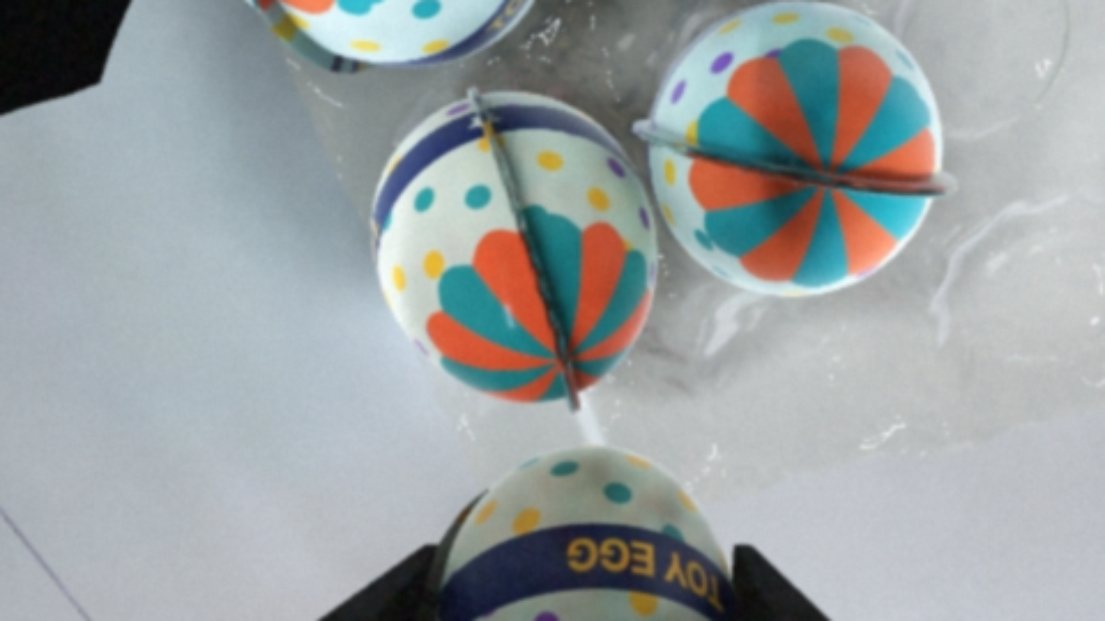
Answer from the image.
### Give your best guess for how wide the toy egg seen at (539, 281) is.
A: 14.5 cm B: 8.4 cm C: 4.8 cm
C: 4.8 cm

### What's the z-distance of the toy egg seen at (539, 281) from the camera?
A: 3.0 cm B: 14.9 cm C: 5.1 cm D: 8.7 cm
D: 8.7 cm

